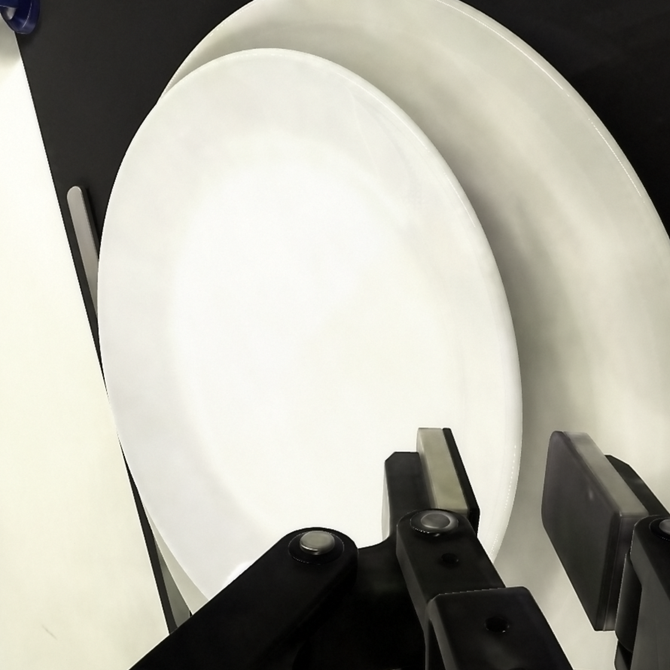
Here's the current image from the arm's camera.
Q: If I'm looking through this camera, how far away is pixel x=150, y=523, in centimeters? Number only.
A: 32.5
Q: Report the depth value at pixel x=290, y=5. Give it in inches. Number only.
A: 8.8
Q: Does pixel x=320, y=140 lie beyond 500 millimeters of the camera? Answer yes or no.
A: No
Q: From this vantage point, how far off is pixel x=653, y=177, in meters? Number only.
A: 0.184
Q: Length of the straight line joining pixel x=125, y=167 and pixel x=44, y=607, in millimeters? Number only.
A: 340
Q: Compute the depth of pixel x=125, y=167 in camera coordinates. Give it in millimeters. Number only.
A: 284
